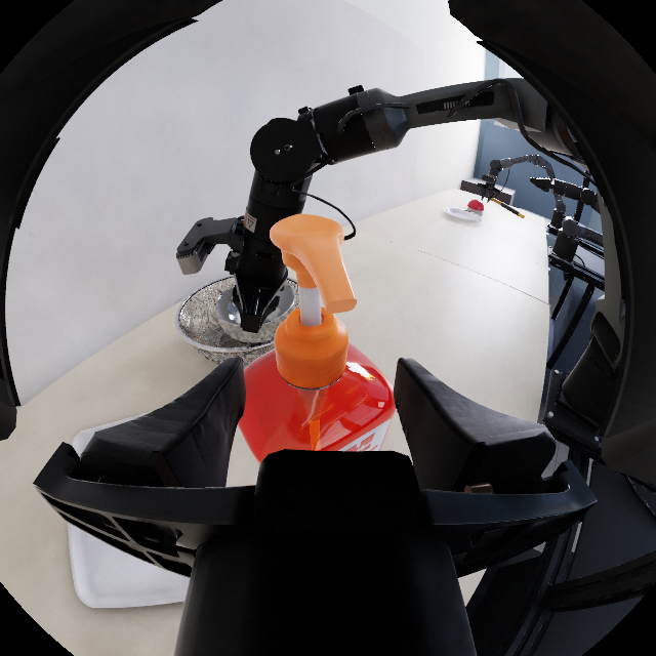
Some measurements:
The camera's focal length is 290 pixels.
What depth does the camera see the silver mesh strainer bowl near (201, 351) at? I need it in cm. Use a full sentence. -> From the viewpoint of this photo, the silver mesh strainer bowl near (201, 351) is 36.5 centimeters away.
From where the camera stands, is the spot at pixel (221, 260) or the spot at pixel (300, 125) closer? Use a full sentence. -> For the spot at pixel (221, 260) versus the spot at pixel (300, 125), closer to the camera is the spot at pixel (300, 125).
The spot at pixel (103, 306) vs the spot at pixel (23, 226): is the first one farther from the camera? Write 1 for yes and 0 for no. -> 1
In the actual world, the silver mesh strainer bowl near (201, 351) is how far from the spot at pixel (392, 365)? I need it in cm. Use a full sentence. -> The segment joining the silver mesh strainer bowl near (201, 351) and the spot at pixel (392, 365) has a length of 28.4 centimeters.
